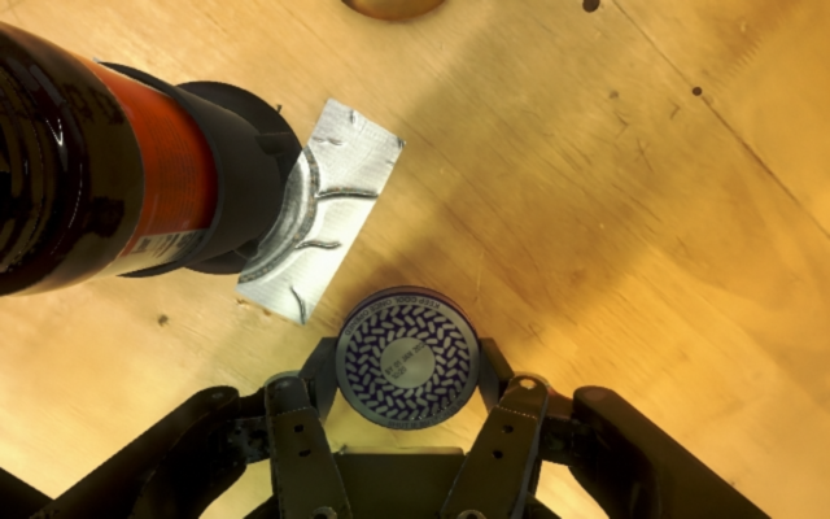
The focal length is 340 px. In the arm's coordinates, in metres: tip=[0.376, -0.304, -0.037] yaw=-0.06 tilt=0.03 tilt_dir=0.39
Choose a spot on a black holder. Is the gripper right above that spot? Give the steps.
Black holder: at (260, 168)
Going straight down, the gripper lands at: (407, 317)
Offset right in the image ≈ -0.069 m
Offset up in the image ≈ 0.086 m
Image right, in the arm's axes = (cos(yaw), sin(yaw)) = (cos(-0.06), sin(-0.06)) = (0.998, -0.060)
Image up, in the arm's axes = (-sin(yaw), cos(yaw)) = (0.060, 0.998)
Move = offset right × image right + offset up × image up = -0.069 × (0.998, -0.060) + 0.086 × (0.060, 0.998) = (-0.064, 0.090) m
New position = tip + move = (0.376, -0.304) + (-0.064, 0.090) = (0.312, -0.214) m
Length of the move = √((-0.064)² + 0.090²) = 0.110 m
Lined up (within 0.02 m)? 0.110 ≥ 0.02, so no
